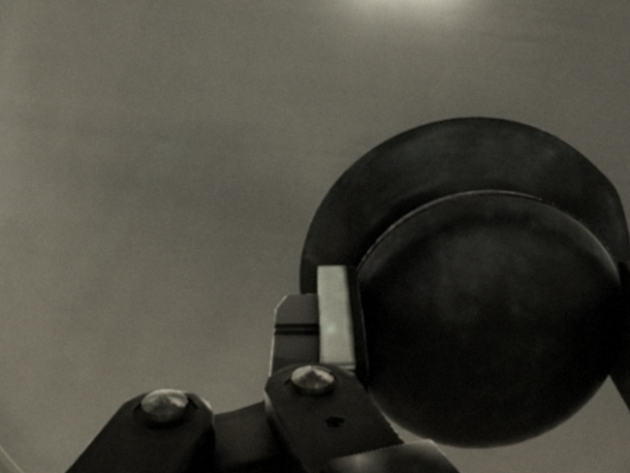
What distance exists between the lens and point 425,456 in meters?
0.098

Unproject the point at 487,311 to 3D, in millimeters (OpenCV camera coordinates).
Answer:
(26, 11, 147)

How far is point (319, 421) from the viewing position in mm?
112

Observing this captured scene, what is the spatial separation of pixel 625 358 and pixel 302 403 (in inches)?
2.62

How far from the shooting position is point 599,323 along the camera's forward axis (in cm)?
15.1

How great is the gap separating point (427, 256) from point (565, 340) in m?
0.025

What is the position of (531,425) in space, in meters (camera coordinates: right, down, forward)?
(0.035, 0.031, 0.157)

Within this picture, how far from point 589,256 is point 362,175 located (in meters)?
0.041

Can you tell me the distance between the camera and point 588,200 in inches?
6.58

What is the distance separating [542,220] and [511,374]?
0.025 m

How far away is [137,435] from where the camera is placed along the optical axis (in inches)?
4.28

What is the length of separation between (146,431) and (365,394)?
2.7cm

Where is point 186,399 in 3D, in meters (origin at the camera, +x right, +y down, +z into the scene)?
(-0.015, 0.020, 0.115)

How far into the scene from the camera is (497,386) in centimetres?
15.2

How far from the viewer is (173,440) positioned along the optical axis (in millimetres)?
108

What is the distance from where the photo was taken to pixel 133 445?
0.107 metres

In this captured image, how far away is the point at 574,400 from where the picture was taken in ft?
0.513

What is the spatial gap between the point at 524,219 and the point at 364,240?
1.19 inches
